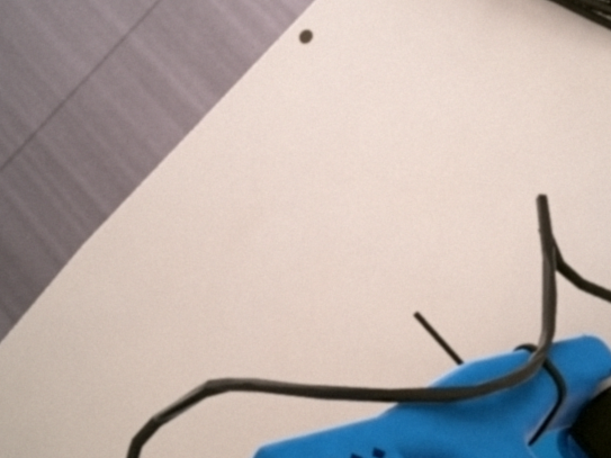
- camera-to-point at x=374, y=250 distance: 0.83 m
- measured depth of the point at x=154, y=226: 0.88 m
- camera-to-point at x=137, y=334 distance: 0.87 m
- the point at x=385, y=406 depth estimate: 0.81 m
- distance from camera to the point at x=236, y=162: 0.87 m
